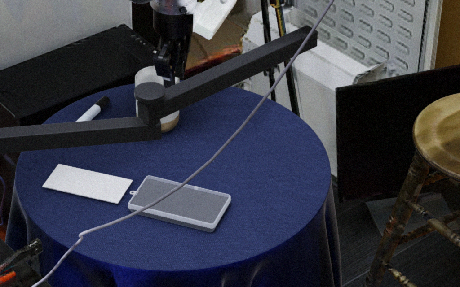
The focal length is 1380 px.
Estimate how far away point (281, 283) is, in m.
2.552
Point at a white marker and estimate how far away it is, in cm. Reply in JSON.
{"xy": [84, 117], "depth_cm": 275.2}
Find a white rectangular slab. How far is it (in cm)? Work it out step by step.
Location: (95, 180)
Edges: (49, 175), (125, 192)
Apparent span = √((125 - 49)² + (192 - 175)²) = 78 px
True span ≈ 15.4 cm
Distance = focal length × true span / apparent span = 1380 × 15.4 / 78 = 272.5 cm
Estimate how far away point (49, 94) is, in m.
3.336
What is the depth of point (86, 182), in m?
2.600
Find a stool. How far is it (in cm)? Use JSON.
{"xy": [444, 115], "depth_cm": 305.5}
